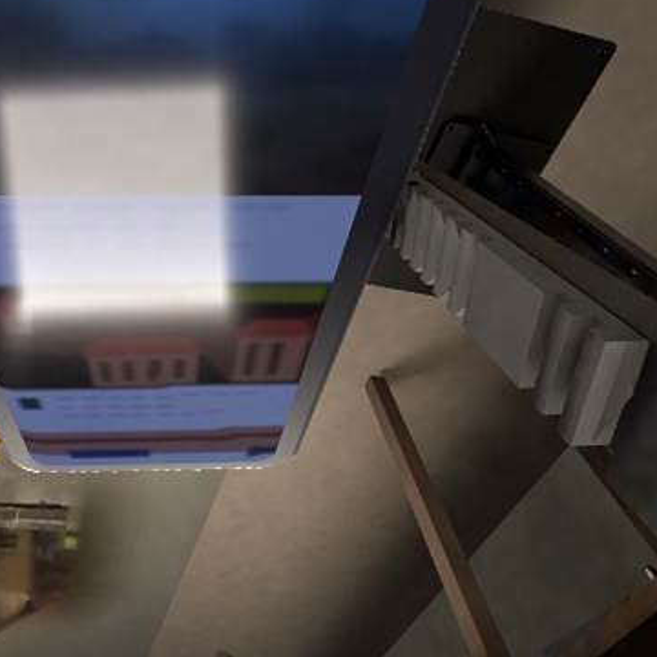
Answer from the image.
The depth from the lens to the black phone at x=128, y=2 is 0.048 m.
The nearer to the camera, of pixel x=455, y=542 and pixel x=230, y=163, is pixel x=230, y=163.
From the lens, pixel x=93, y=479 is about 1.793 m away.
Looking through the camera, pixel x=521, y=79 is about 0.837 m away.
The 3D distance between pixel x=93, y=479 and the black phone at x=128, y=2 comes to 1.987 m.
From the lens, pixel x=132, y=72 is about 0.054 m away.
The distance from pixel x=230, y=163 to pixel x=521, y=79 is 0.902 m.
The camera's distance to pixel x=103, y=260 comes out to 0.080 m.
